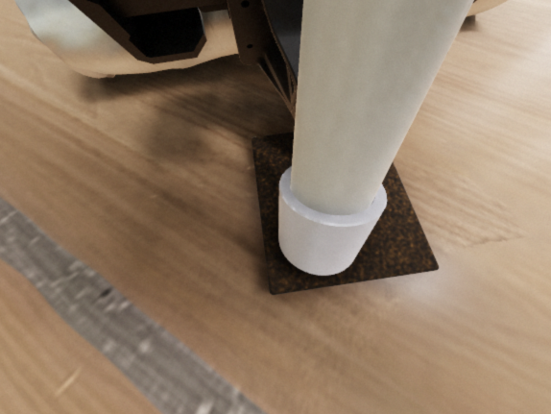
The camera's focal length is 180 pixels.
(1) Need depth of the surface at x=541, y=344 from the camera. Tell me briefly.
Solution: About 8.2cm from the camera.
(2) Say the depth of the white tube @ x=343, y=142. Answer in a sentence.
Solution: That's 3.7cm.
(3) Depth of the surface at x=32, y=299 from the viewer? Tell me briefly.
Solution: Roughly 9.2cm.
